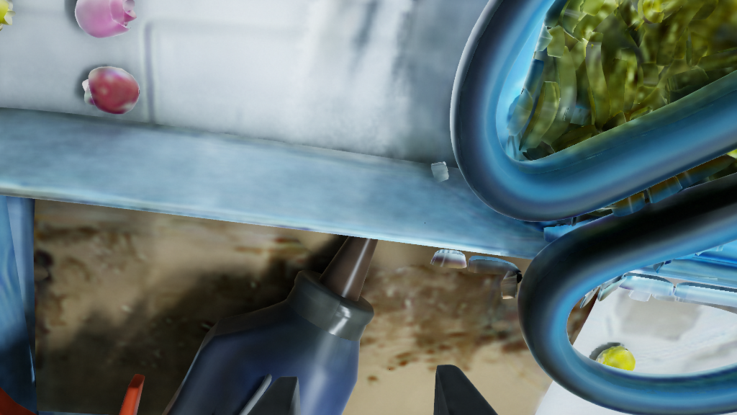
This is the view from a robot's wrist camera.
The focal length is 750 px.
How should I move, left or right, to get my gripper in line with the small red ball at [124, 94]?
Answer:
left
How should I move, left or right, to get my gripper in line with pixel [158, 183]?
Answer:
left
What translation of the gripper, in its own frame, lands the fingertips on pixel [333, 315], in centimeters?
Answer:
left: 0.7 centimeters, then down: 1.0 centimeters, then forward: 3.5 centimeters
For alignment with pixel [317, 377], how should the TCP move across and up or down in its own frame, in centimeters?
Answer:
left: 1.0 centimeters, then down: 2.0 centimeters
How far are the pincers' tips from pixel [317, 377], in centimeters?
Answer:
3.6 centimeters
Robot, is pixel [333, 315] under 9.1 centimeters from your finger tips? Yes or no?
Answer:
yes
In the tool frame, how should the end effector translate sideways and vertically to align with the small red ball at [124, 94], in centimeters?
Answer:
left: 4.7 centimeters, then up: 3.0 centimeters
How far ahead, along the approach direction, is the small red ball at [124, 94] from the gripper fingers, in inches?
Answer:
2.0 inches
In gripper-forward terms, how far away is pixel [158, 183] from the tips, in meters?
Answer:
0.032 meters
